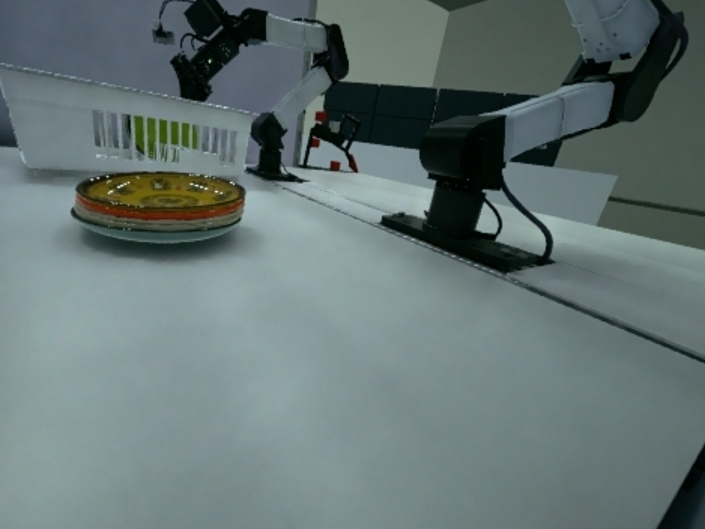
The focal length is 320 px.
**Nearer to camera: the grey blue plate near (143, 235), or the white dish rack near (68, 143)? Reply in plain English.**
Of the grey blue plate near (143, 235) and the white dish rack near (68, 143), the lower depth value goes to the grey blue plate.

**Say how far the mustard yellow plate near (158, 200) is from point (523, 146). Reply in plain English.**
The real-world distance between the mustard yellow plate near (158, 200) and point (523, 146) is approximately 43.2 centimetres.

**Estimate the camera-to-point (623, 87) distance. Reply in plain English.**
Looking through the camera, point (623, 87) is about 45.8 centimetres away.

